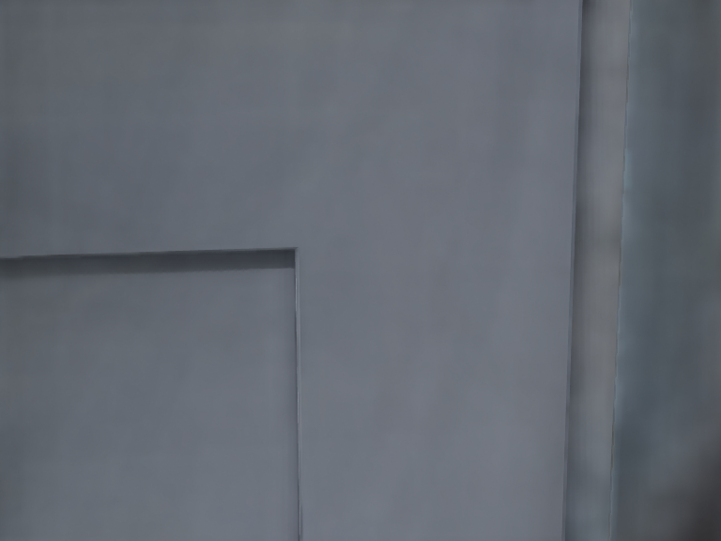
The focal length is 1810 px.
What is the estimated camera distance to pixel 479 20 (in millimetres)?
462

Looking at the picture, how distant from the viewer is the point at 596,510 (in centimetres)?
53.1

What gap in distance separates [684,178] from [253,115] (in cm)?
12.3

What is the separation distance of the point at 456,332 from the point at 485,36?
81 mm

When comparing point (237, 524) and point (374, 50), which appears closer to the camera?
point (374, 50)

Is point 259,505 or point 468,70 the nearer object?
point 468,70

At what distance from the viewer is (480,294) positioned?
0.485 m

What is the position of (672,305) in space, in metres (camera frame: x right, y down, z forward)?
(0.088, 0.010, 0.510)

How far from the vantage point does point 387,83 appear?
0.465 metres

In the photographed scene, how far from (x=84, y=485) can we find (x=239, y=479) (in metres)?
0.042

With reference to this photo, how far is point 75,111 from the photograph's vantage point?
0.460 m

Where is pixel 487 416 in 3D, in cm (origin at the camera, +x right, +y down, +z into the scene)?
(3.5, 4.0, 49.6)

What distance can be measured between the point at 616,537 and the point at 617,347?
2.33 inches

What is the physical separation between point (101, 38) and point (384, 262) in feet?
0.309

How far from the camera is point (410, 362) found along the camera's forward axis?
48.9cm

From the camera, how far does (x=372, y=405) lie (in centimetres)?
49.2

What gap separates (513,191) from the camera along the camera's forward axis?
477 mm

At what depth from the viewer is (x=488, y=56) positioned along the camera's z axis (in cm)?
46.5

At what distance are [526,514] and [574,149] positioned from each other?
10.5cm

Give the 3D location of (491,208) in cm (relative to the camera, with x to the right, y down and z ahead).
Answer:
(3.5, -1.6, 47.8)

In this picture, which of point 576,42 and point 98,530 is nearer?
point 576,42
